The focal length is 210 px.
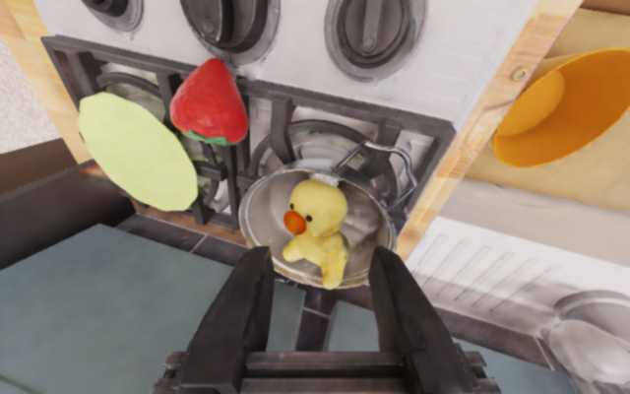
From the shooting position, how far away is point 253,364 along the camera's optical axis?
0.063 m

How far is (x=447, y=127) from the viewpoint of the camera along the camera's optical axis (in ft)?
0.375

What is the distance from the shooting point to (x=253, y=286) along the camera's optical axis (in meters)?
0.073

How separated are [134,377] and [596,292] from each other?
346 millimetres

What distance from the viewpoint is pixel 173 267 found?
18.8 cm

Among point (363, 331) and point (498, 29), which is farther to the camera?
point (363, 331)

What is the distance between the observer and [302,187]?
12.0 cm

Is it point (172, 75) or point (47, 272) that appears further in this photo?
point (47, 272)

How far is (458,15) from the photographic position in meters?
0.095

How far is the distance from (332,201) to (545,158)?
0.634 feet

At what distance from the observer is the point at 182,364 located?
6.1 cm

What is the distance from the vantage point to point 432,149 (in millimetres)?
125

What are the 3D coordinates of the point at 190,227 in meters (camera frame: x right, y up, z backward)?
(-0.157, -0.038, -0.261)

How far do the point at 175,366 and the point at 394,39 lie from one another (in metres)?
0.151

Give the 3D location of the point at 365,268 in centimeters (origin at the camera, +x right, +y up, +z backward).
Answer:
(3.5, -4.9, -14.2)

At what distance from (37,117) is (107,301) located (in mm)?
1499
